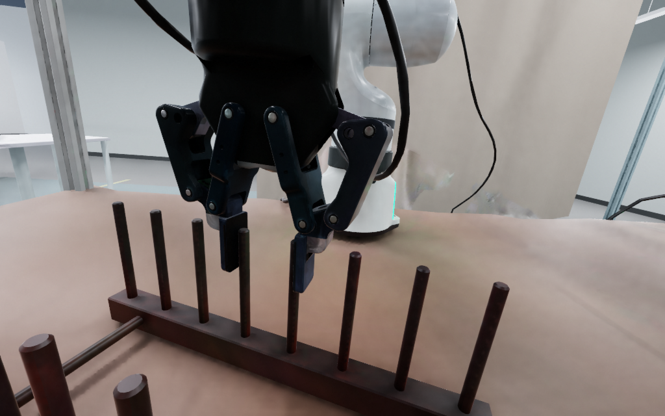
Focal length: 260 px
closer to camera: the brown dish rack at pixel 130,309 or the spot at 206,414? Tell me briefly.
The spot at 206,414, by the look of it.

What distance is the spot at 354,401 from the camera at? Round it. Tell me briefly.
Around 7 inches.

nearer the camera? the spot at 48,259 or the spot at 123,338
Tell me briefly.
Should be the spot at 123,338.

